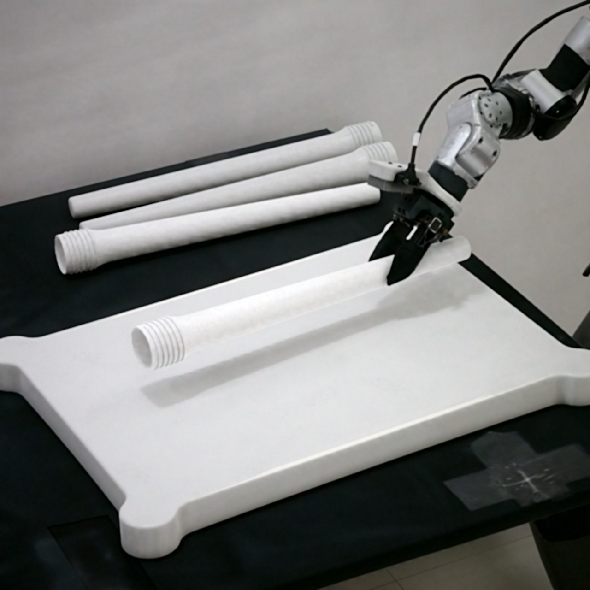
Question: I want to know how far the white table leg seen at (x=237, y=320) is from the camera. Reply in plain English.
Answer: Measured from the camera, the white table leg seen at (x=237, y=320) is 2.34 metres away.

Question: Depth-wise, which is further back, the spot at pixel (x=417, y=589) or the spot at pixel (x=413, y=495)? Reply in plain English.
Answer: Comparing the spot at pixel (x=413, y=495) and the spot at pixel (x=417, y=589), the more distant object is the spot at pixel (x=417, y=589).

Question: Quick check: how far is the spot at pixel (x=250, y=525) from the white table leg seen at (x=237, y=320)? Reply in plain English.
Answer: The distance of the spot at pixel (x=250, y=525) from the white table leg seen at (x=237, y=320) is about 0.26 metres.

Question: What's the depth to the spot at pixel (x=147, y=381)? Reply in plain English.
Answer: From where the picture was taken, the spot at pixel (x=147, y=381) is about 2.37 metres away.

